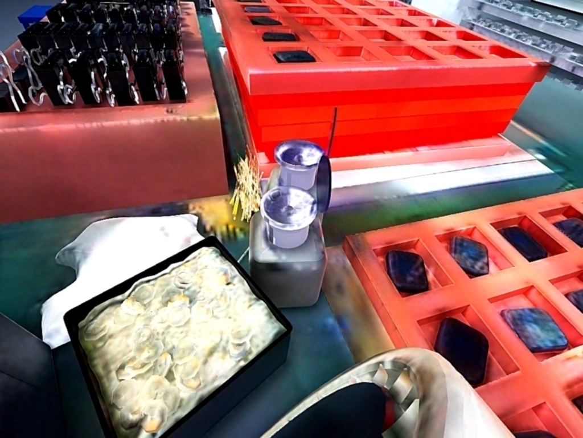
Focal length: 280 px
(1) From this vantage point, how far off is the black open box seen at (x=269, y=363)? Give it in millimetres.
Solution: 179
(2) What's the depth of the point at (x=292, y=237) in this frame? Give it in millimetres.
Solution: 187
(3) From this vantage point, how far off is the point at (x=575, y=287)? Give it in millimetres.
Solution: 263
(4) Work out how far the point at (x=108, y=349) is from the camera's viewpoint. Give it in millimetres.
Solution: 163
(5) Length of the straight line joining the black open box seen at (x=269, y=363) and the point at (x=292, y=237)? Give it in millimetres.
Solution: 80
